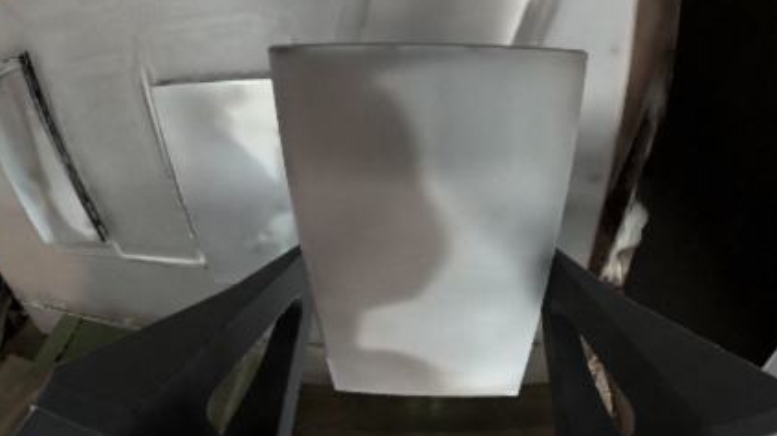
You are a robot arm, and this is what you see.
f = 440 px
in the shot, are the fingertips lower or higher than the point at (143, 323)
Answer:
Higher.
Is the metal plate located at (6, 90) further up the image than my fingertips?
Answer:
Yes.
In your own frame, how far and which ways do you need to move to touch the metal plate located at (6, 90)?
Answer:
21.5 centimeters left, then 4.0 centimeters up, then 5.4 centimeters forward.
